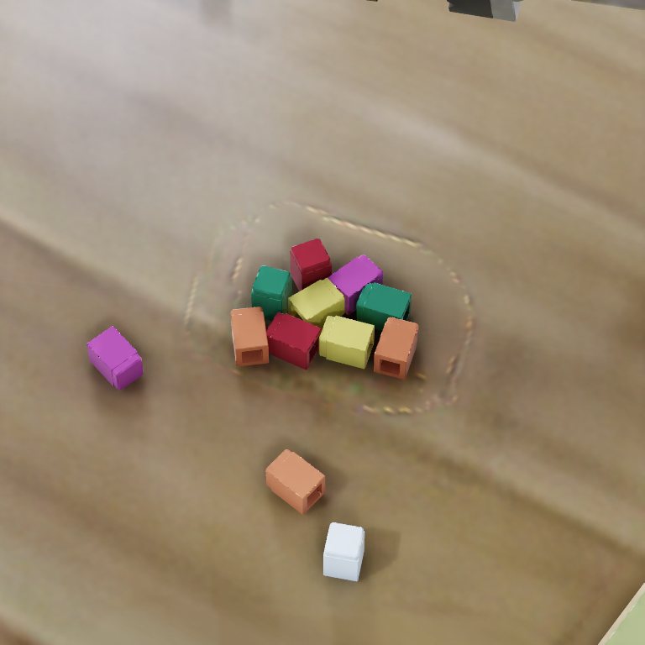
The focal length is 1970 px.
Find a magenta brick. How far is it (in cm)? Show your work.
Location: (112, 356)
Edges: (95, 337), (135, 379)
Size in pixels = √((135 − 95)² + (379 − 337)²) = 58 px
True size ≈ 1.3 cm
Distance from the camera = focal length × true size ÷ size in pixels = 1970 × 1.3 ÷ 58 = 44.2 cm
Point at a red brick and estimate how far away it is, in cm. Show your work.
Location: (280, 332)
Edges: (284, 360), (301, 320)
Size in pixels = √((301 − 284)² + (360 − 320)²) = 43 px
True size ≈ 1.0 cm
Distance from the camera = focal length × true size ÷ size in pixels = 1970 × 1.0 ÷ 43 = 45.8 cm
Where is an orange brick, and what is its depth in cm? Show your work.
Location: (306, 490)
Edges: (272, 462), (318, 498)
Size in pixels = √((318 − 272)² + (498 − 462)²) = 58 px
True size ≈ 1.3 cm
Distance from the camera = focal length × true size ÷ size in pixels = 1970 × 1.3 ÷ 58 = 44.2 cm
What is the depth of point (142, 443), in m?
0.451
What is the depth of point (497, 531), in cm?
43.9
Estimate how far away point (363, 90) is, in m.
0.510
